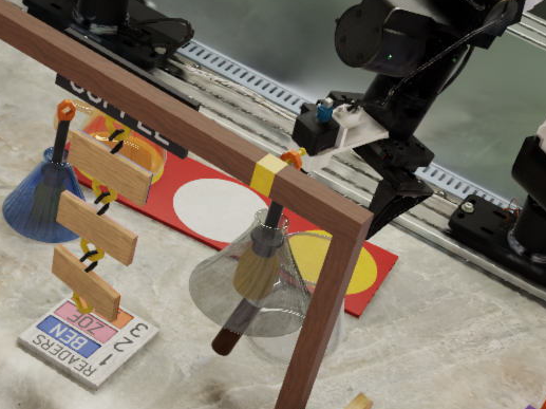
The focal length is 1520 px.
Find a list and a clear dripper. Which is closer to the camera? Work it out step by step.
List: pixel (55, 351), depth ~ 146.3 cm
Clear dripper: pixel (262, 287), depth ~ 127.4 cm
Comparison: 127.4 < 146.3
Answer: clear dripper
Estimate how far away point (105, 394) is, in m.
1.443
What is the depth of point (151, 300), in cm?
156.2
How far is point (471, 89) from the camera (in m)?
2.031
